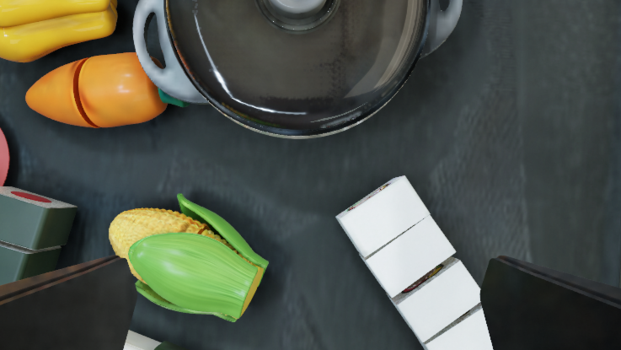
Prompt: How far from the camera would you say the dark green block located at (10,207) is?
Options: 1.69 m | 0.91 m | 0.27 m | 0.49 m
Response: 0.27 m

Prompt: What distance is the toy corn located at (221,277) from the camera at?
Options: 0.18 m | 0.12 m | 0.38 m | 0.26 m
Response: 0.26 m

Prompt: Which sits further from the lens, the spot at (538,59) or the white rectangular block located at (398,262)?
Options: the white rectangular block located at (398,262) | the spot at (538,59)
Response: the spot at (538,59)

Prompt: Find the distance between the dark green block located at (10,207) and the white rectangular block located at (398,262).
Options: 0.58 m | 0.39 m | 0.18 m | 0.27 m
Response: 0.18 m

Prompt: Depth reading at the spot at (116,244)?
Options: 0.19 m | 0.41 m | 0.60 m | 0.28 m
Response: 0.28 m

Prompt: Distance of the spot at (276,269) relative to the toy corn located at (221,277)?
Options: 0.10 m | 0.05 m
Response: 0.05 m

